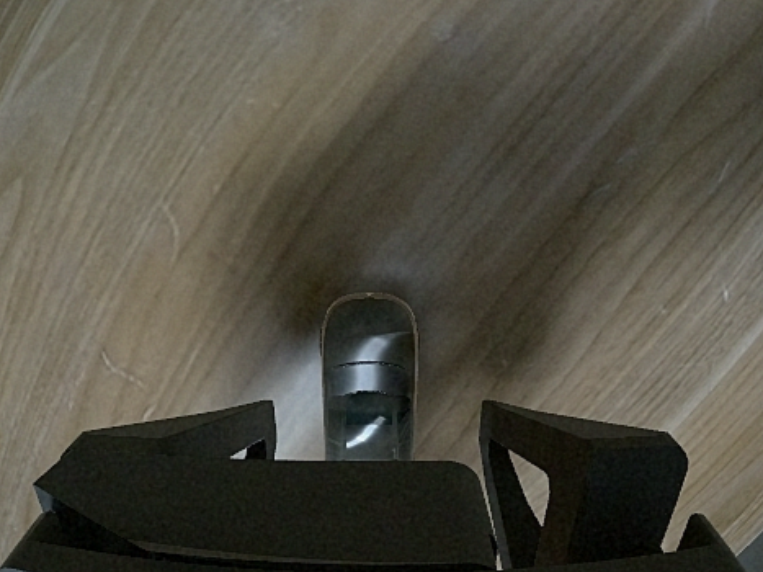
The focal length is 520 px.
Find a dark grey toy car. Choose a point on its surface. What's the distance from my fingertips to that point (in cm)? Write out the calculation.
Where the fingertips would meet: at (377, 419), depth ≈ 15.7 cm
Dark grey toy car: at (383, 360), depth ≈ 15.7 cm
Ahead = object depth - fingertip depth = 15.7 - 15.7 = 0.0 cm
Right of the fingertips ≈ 0.2 cm
Down from the fingertips ≈ -1.8 cm
Total distance = sqrt(ahead^2 + right^2 + down^2) = sqrt(0.0^2 + 0.2^2 + (-1.8)^2) = 1.8 cm
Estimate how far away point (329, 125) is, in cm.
14.6
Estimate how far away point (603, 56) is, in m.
0.137
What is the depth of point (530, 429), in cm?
10.7
